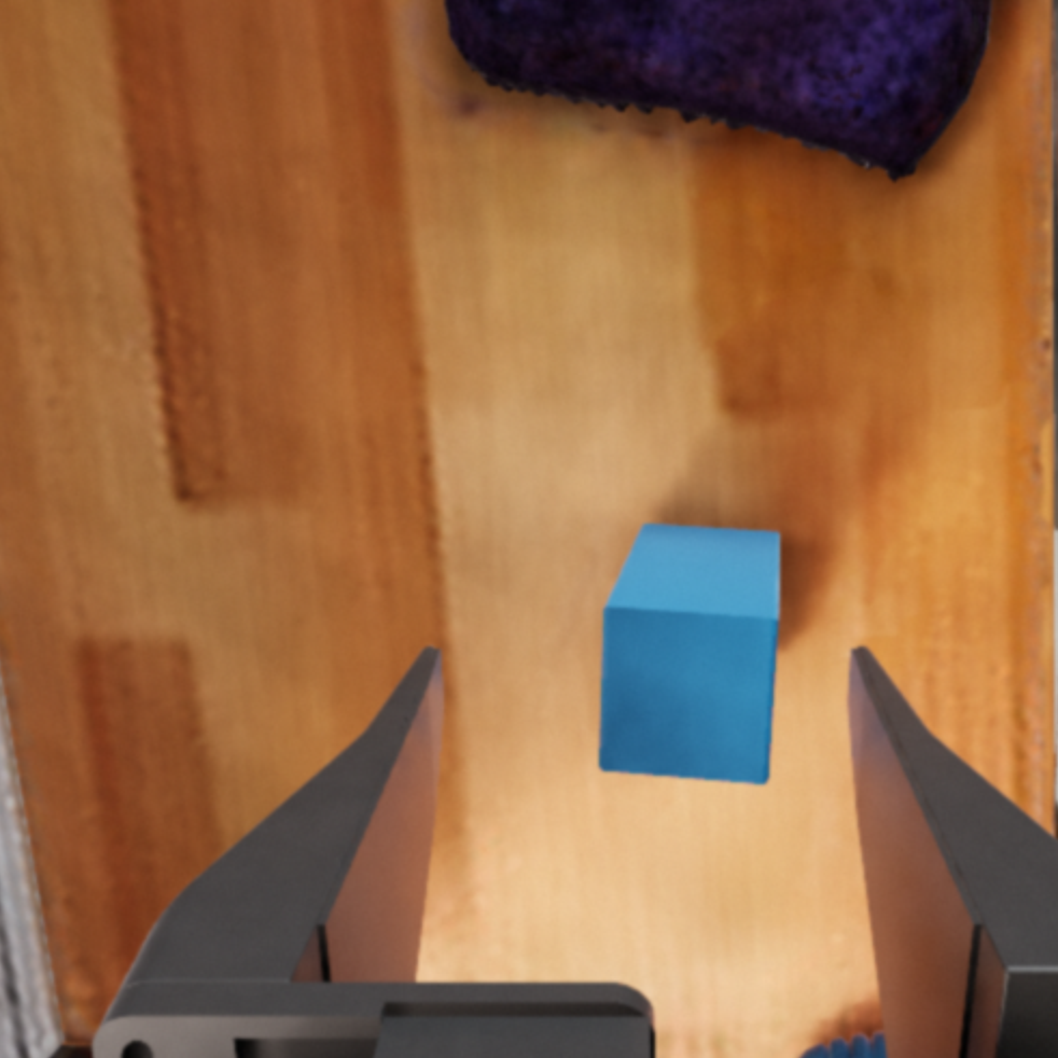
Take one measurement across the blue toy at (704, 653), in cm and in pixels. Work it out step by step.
True size ~ 3.0 cm
Edge pixels: (603, 647), (775, 658)
Size in pixels = sqrt((775 - 603)**2 + (658 - 647)**2) = 172 px
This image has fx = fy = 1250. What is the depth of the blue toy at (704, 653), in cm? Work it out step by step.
Distance = focal length * true size / size in pixels = 1250 * 3.0 / 172 = 21.8 cm
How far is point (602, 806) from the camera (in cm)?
28.7
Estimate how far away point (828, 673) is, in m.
0.275
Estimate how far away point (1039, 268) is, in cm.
25.3
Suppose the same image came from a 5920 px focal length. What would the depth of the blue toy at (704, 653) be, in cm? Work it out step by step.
Distance = focal length * true size / size in pixels = 5920 * 3.0 / 172 = 103.3 cm
